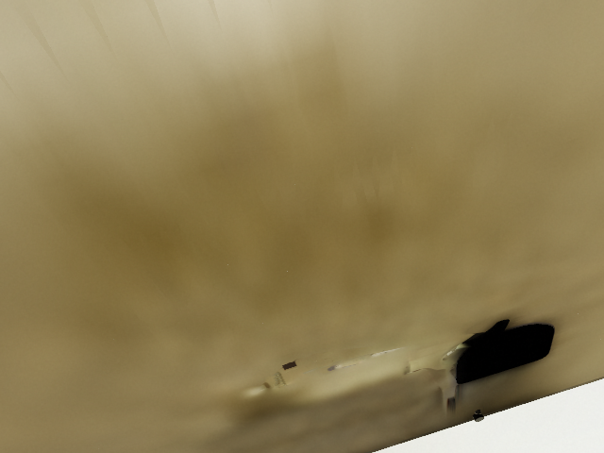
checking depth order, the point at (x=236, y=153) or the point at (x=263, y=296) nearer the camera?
The point at (x=236, y=153)
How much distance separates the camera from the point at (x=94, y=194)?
~1.08 m
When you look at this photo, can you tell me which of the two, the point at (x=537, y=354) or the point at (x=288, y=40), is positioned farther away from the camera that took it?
The point at (x=537, y=354)
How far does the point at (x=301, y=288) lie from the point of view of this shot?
~1.46 m
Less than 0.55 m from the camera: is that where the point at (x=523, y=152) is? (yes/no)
No
